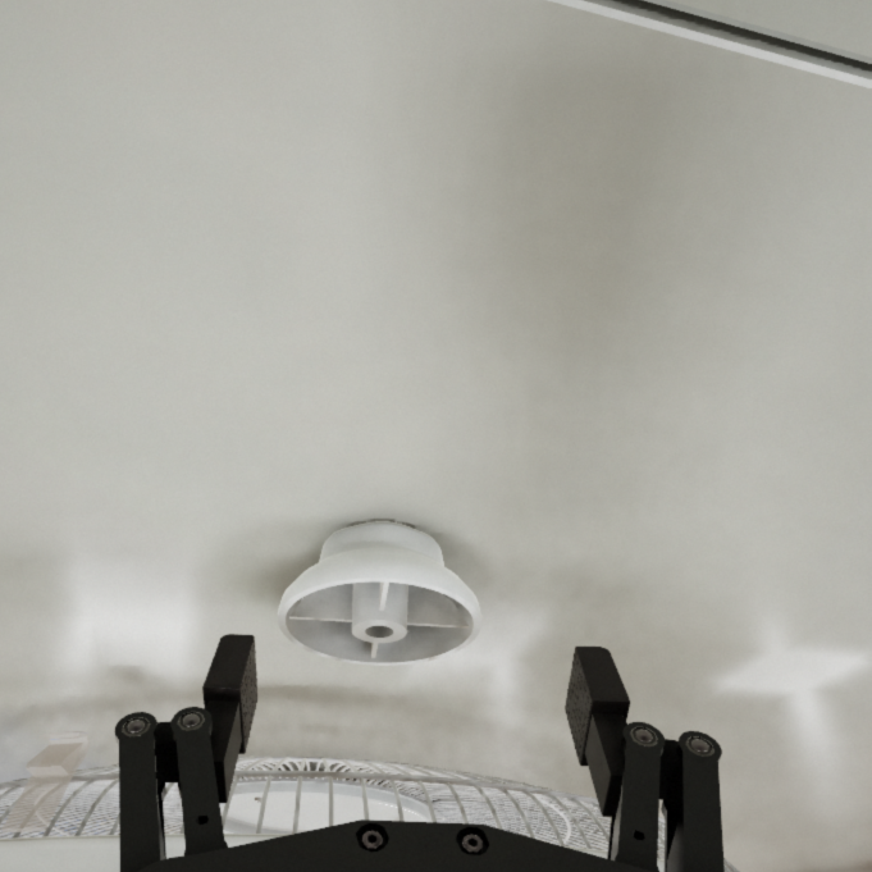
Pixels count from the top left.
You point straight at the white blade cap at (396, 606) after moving 0.004 m left and 0.003 m up.
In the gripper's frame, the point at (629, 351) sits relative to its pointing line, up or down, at 0.073 m up.
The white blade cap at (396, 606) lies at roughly 0.194 m from the camera.
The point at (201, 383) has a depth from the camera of 0.159 m.
